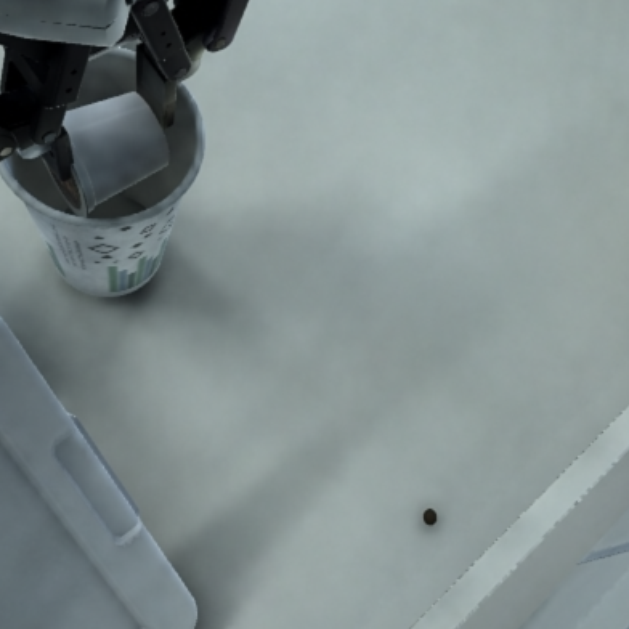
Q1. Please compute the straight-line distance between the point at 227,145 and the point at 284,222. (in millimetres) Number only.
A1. 57

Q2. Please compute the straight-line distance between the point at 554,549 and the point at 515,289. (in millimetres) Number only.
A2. 199

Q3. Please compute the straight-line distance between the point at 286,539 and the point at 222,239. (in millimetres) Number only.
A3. 168

